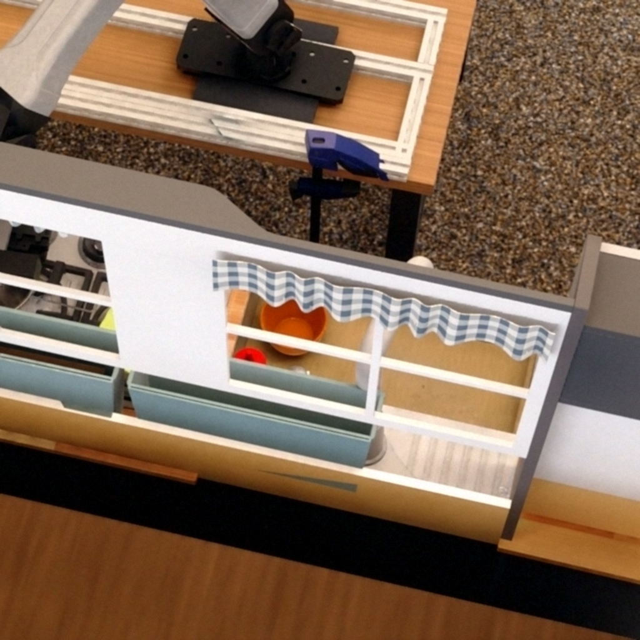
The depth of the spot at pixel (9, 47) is 1.8 m.
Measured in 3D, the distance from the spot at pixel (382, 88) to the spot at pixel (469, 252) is 0.6 m.
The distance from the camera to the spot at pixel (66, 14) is 1.8 m.
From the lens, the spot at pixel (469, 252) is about 2.7 m away.
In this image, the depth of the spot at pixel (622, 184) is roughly 2.8 m.
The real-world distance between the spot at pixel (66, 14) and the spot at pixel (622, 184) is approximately 1.2 m.
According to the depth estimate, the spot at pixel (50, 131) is 2.8 m from the camera.
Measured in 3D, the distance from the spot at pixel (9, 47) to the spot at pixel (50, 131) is 1.0 m.
